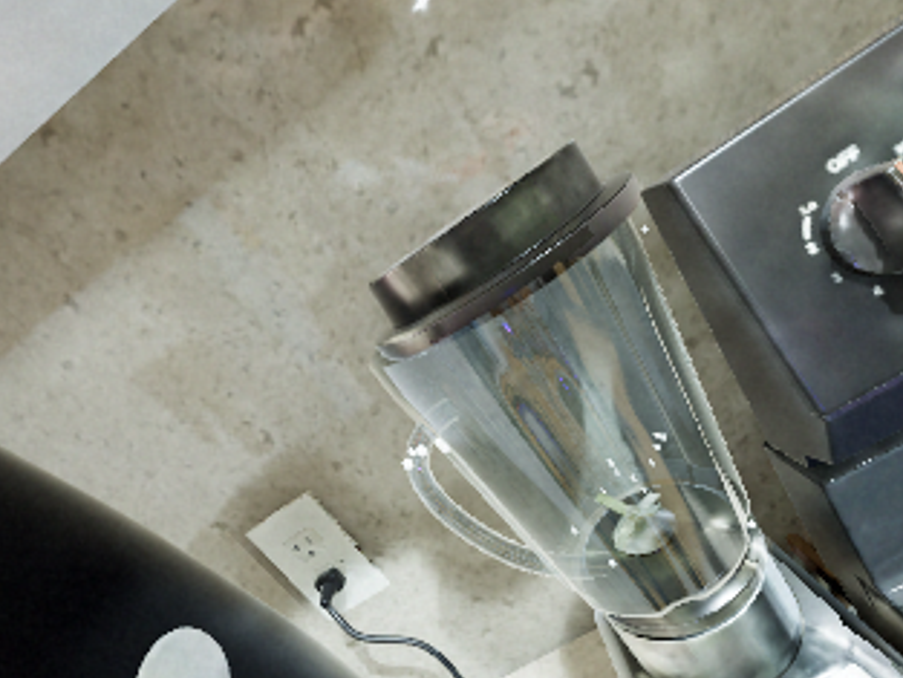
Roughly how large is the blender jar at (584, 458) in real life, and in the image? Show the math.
True span: about 14.4 cm
Edge pixels: (440, 519), (709, 407)
Apparent span = sqrt((709 - 440)^2 + (519 - 407)^2) = 291 px
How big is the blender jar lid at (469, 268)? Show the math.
True span: about 13.6 cm
Edge pixels: (384, 326), (614, 173)
Apparent span = sqrt((614 - 384)^2 + (326 - 173)^2) = 276 px
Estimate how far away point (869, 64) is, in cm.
21.3
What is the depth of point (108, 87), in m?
0.303
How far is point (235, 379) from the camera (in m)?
0.364
